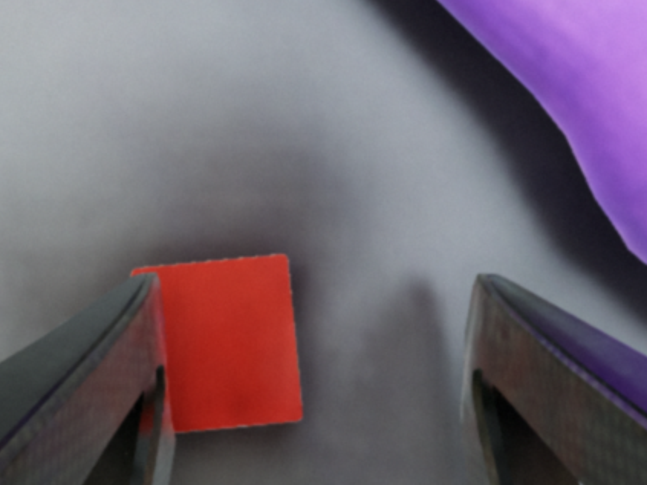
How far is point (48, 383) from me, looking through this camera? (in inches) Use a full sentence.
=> Point (48, 383) lies at roughly 2.0 inches from the camera.
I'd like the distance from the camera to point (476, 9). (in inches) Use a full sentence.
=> Looking through the camera, point (476, 9) is about 3.7 inches away.
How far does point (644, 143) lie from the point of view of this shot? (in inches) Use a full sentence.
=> Along the camera's viewing axis, point (644, 143) is 3.2 inches out.
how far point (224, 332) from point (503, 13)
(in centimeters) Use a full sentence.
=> Measured point to point, point (224, 332) and point (503, 13) are 6.3 centimeters apart.
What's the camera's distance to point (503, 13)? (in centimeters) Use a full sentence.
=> Relative to the camera, point (503, 13) sits at a depth of 9.0 centimeters.
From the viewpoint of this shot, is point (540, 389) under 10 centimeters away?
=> yes
